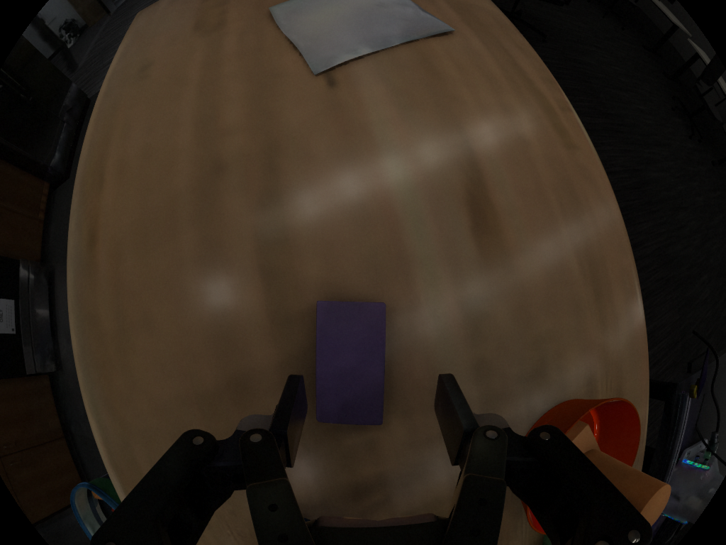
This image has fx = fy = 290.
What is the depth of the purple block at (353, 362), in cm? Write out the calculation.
Real size ~ 3.8 cm
Edges: (315, 362), (384, 363)
Size in pixels = sqrt((384 - 315)**2 + (363 - 362)**2) = 69 px
Depth = focal length * real size / size in pixels = 290 * 3.8 / 69 = 16.0 cm
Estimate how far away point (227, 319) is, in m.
0.19
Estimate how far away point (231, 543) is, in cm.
16.3
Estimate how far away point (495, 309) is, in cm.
19.2
